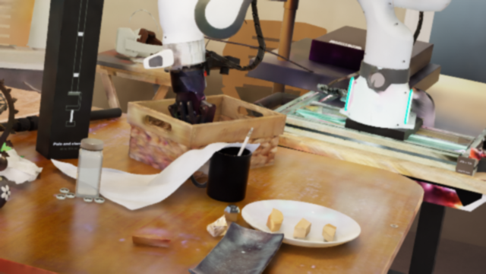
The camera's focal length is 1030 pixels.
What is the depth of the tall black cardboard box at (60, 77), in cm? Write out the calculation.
Actual size ≈ 10.6 cm
Endpoints: (42, 76), (94, 81)
Size in the image = √((94 − 42)² + (81 − 76)²) = 52 px
Depth = focal length × actual size / size in the image = 1030 × 10.6 / 52 = 210.0 cm
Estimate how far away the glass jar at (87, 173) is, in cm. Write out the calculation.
Actual size ≈ 4.4 cm
Endpoints: (76, 172), (100, 175)
Size in the image = √((100 − 76)² + (175 − 172)²) = 24 px
Depth = focal length × actual size / size in the image = 1030 × 4.4 / 24 = 188.8 cm
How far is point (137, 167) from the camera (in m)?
2.14
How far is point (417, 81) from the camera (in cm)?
286.6
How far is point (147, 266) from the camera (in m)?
1.64
